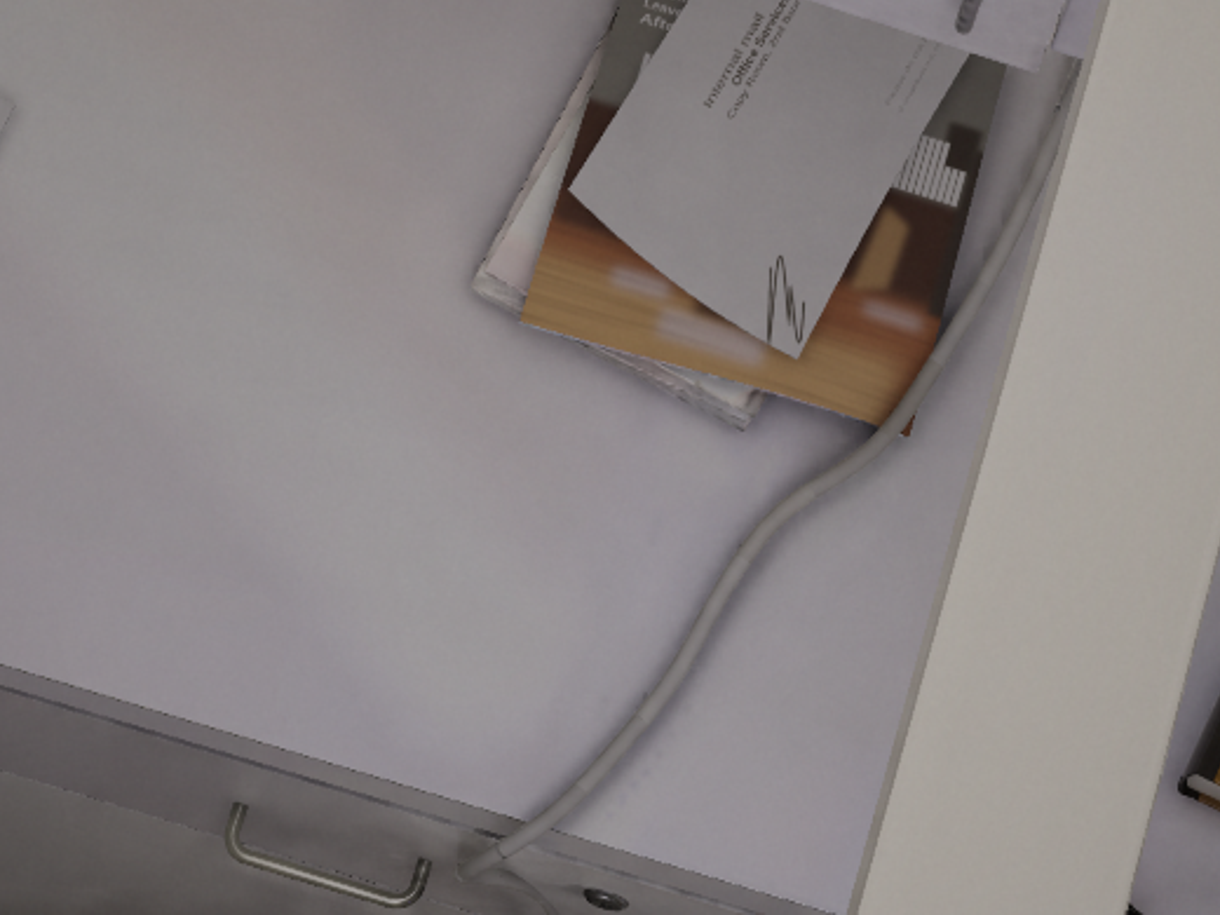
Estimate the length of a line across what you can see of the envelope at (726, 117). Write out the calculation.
True size ~ 14.3 cm
Opposite edges: (643, 70), (879, 204)
Size in pixels = sqrt((879 - 643)**2 + (204 - 70)**2) = 271 px
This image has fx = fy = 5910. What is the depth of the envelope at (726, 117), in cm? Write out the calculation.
Distance from the camera = focal length * true size / size in pixels = 5910 * 14.3 / 271 = 311.9 cm
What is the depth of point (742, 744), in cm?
300.5
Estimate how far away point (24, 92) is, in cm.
311.2
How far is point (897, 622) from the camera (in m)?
3.033
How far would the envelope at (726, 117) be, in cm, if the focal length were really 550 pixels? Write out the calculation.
Distance from the camera = focal length * true size / size in pixels = 550 * 14.3 / 271 = 29.0 cm
